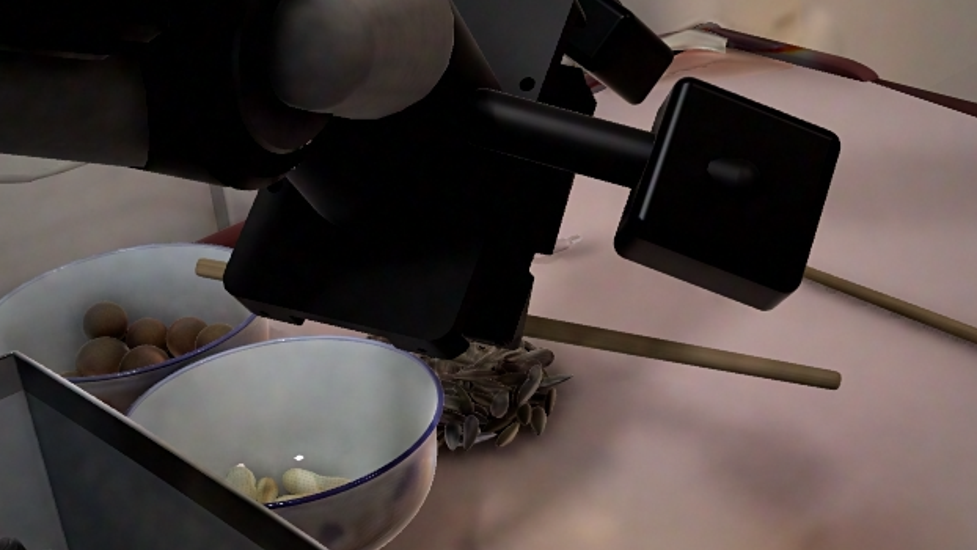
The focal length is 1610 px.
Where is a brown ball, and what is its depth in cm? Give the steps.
Position in the image: (110, 315)
Opposite edges: (83, 321), (128, 321)
Apparent span = 128 - 83 = 45 px
True span: about 2.2 cm
Depth = focal length * true span / apparent span = 1610 * 2.2 / 45 = 78.7 cm
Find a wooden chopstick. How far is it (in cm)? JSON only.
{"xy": [652, 349], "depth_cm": 49.3}
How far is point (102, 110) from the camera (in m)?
0.277
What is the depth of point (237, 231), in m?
0.971
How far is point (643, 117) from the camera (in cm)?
111.8
